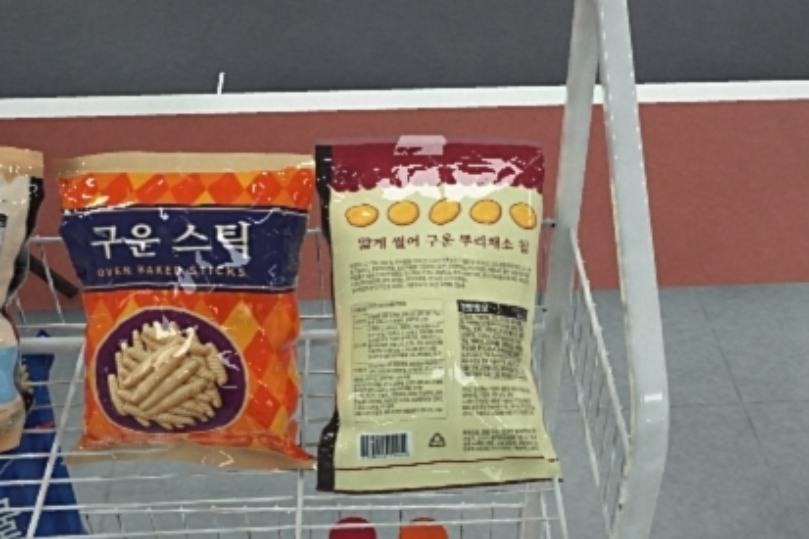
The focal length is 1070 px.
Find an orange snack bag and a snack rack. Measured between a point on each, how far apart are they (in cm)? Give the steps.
Orange snack bag: at (218, 398), depth ~ 65.3 cm
Snack rack: at (631, 214), depth ~ 53.2 cm
Gap across the image ~ 25.0 cm
Depth gap = 65.3 - 53.2 = 12.1 cm
Straight-line distance = sqrt(gap across the image**2 + depth gap**2) = sqrt(25.0**2 + 12.1**2) = 27.8 cm
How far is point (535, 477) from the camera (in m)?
0.68
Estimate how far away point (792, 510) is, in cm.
184.7
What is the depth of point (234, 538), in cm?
178.5
